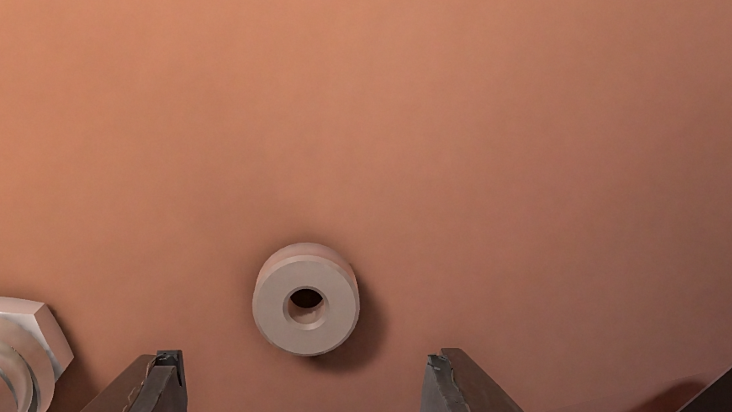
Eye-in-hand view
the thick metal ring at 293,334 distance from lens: 11.6cm
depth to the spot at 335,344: 11.7cm
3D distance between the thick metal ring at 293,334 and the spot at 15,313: 4.5cm
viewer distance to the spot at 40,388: 11.0cm
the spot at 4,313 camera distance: 11.4cm
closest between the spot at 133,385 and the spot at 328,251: the spot at 133,385
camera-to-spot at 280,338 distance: 11.6cm
